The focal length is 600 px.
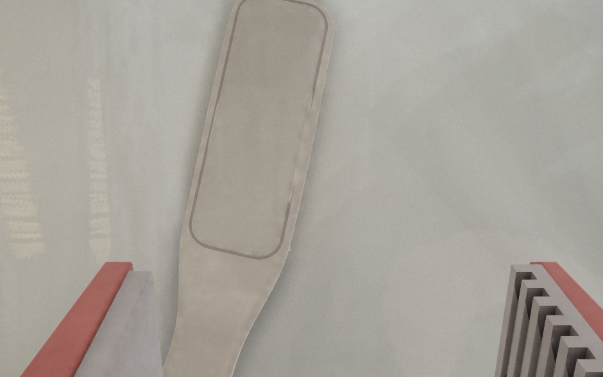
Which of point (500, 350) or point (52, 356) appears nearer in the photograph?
point (52, 356)

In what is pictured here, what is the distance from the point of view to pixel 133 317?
2.79 inches

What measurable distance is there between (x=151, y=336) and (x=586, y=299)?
55mm

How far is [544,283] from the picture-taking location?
0.248ft

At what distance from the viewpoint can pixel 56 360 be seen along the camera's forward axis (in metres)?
0.061

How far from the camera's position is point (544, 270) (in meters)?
0.079

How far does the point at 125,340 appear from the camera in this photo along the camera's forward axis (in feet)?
0.221

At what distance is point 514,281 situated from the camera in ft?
0.259

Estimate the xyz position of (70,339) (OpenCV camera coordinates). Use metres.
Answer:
(-0.025, 0.016, 0.065)

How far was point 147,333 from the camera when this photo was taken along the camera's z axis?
0.255 ft

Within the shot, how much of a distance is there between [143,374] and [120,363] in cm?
1.1

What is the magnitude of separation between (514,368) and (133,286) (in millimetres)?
51

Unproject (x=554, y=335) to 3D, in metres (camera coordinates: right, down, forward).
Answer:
(0.028, 0.017, 0.068)

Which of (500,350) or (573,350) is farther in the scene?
(500,350)

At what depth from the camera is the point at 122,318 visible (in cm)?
6.9

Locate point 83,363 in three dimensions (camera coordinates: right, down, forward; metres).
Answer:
(-0.022, 0.018, 0.062)

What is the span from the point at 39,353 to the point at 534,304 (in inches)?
2.22

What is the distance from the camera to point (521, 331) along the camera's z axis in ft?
0.252
